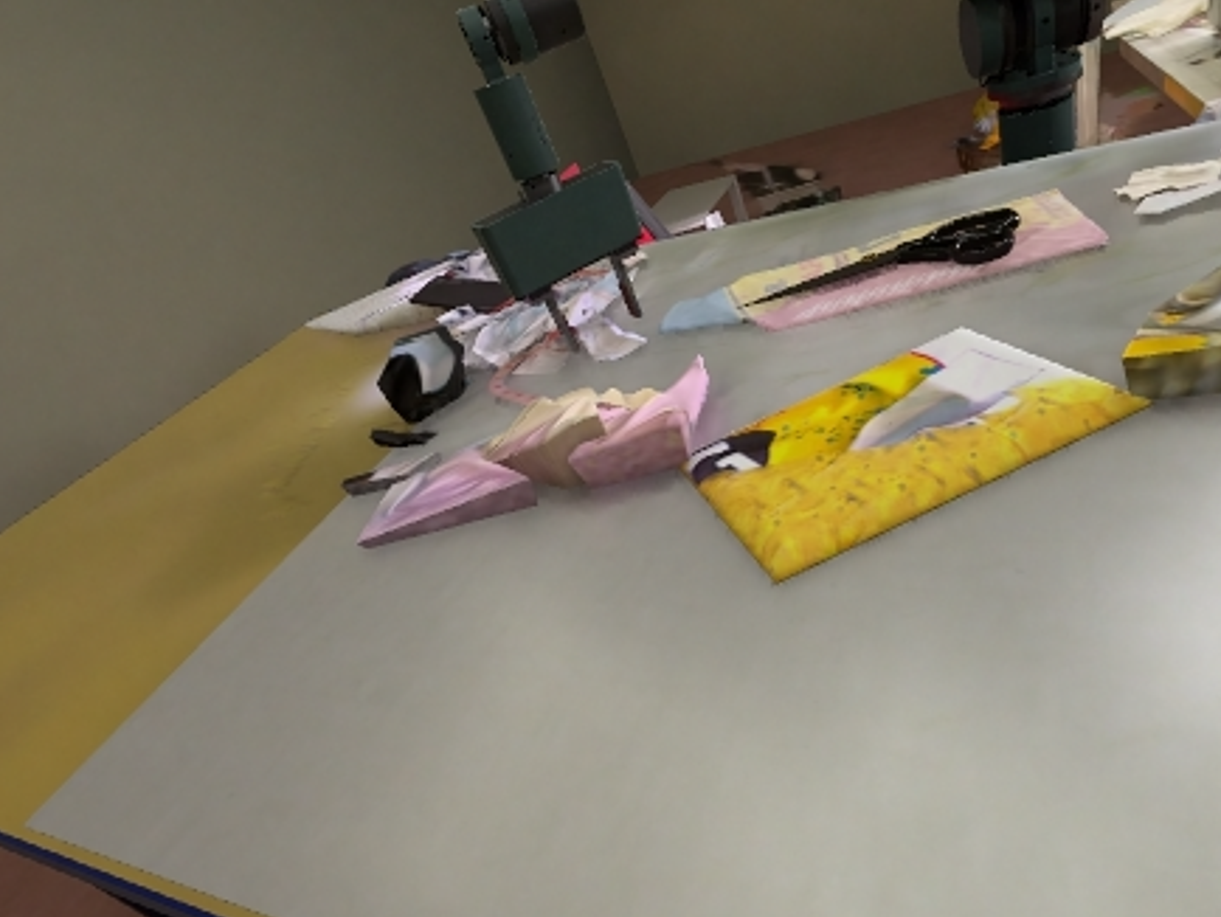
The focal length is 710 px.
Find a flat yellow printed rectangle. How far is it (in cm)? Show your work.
Position in the image: (960, 403)
Edges: (723, 522), (1057, 364)
Apparent size = sqrt((1057 - 723)^2 + (522 - 364)^2) = 369 px
Real size ≈ 25.2 cm
Distance = focal length * real size / apparent size = 710 * 25.2 / 369 = 48.5 cm
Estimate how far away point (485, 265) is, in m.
1.074
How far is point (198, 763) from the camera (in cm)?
45.8
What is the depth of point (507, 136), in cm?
64.1
